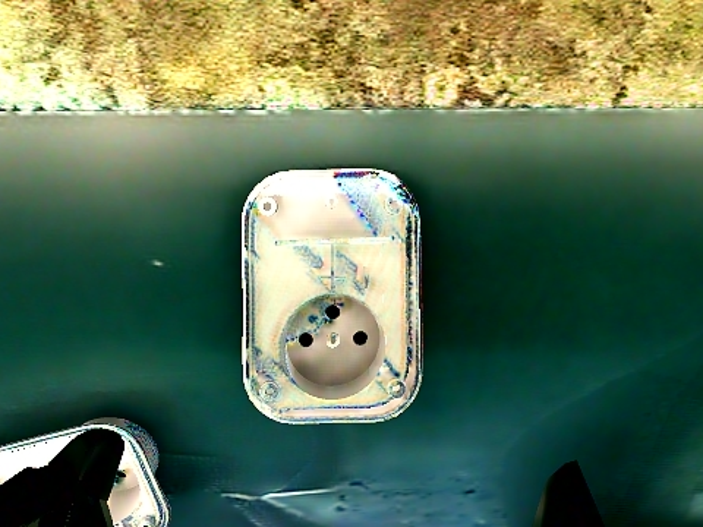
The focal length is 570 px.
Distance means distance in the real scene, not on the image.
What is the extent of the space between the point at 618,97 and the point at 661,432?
5.58 inches

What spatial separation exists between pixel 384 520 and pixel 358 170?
16.0cm

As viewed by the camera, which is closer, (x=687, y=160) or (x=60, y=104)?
(x=60, y=104)

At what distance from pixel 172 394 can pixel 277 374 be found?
6.0 cm

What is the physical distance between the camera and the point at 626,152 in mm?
188

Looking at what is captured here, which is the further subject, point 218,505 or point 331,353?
point 218,505

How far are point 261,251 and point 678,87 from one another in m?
0.137

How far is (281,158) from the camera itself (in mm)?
181

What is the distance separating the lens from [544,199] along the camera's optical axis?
19.3 cm

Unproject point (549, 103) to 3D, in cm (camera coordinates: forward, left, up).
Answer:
(17.6, -6.0, 4.9)

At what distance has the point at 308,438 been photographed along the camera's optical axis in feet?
0.752

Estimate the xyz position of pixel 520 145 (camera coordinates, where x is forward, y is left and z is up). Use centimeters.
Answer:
(18.4, -5.4, 3.8)

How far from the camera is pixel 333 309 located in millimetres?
205

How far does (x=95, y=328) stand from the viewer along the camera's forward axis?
202 millimetres

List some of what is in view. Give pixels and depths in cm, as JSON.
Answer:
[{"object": "white housing", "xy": [337, 229], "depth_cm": 18.2}]

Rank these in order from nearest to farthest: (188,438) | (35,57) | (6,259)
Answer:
(35,57) < (6,259) < (188,438)

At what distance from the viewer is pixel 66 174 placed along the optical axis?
178mm

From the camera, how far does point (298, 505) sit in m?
0.244
